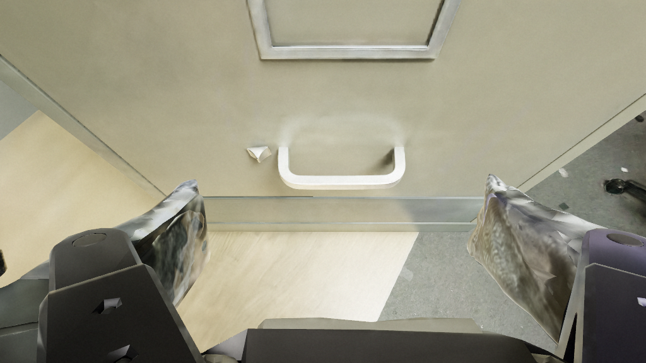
- The surface at column 585, row 14 or the surface at column 275, row 166, farther from camera? Tell me briefly.
- The surface at column 275, row 166 is farther.
- Need the closer of the surface at column 111, row 206 and the surface at column 252, row 2 to the camera. Tell me briefly.
- The surface at column 252, row 2 is the nearer one.
- Say whether the surface at column 118, row 97 is located less than 9cm from the camera that shot this. Write 1 for yes and 0 for no.
- 0
